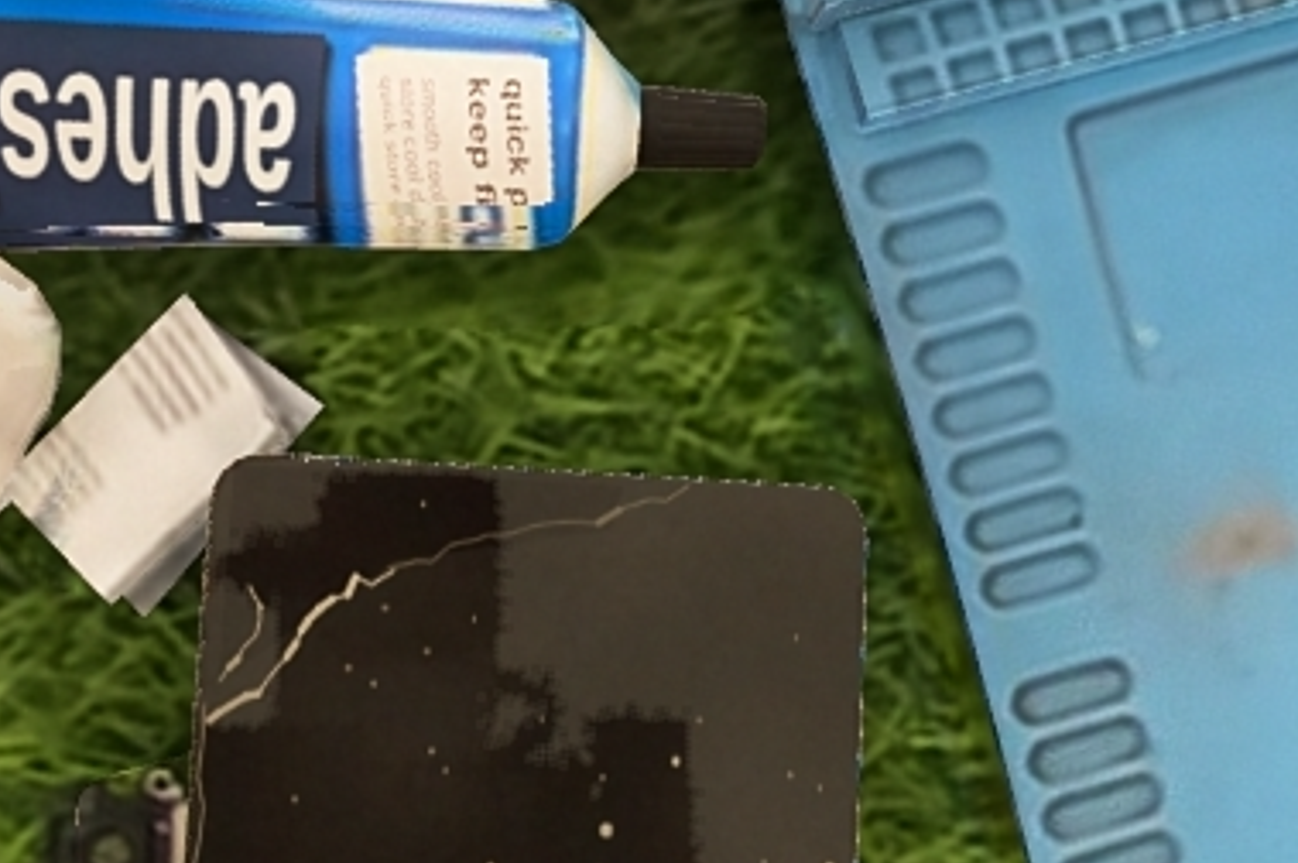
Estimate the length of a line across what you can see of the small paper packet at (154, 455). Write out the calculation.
Actual span ≈ 3.3 cm
Edge pixels: (67, 557), (246, 349)
Span in pixels = √((246 − 67)² + (557 − 349)²) = 274 px
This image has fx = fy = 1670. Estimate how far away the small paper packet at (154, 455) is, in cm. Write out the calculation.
Distance = focal length × actual span / span in pixels = 1670 × 3.3 / 274 = 20.1 cm
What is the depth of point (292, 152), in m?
0.190
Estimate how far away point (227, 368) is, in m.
0.199
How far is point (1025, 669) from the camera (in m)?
0.197
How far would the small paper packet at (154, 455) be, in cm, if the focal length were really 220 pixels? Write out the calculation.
Distance = focal length × actual span / span in pixels = 220 × 3.3 / 274 = 2.6 cm
